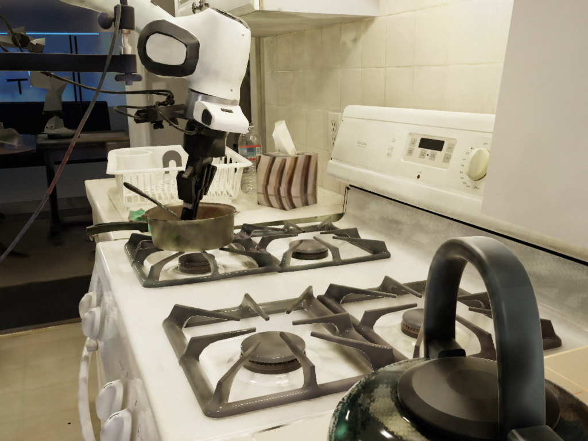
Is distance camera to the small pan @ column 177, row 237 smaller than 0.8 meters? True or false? false
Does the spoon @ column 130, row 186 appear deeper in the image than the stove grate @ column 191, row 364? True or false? true
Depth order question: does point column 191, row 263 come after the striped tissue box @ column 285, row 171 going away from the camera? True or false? false
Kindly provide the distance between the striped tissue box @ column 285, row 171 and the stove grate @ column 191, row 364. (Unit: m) 0.793
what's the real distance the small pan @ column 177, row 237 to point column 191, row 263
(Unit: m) 0.070
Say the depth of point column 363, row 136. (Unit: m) 1.224
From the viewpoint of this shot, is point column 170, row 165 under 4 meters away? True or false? true
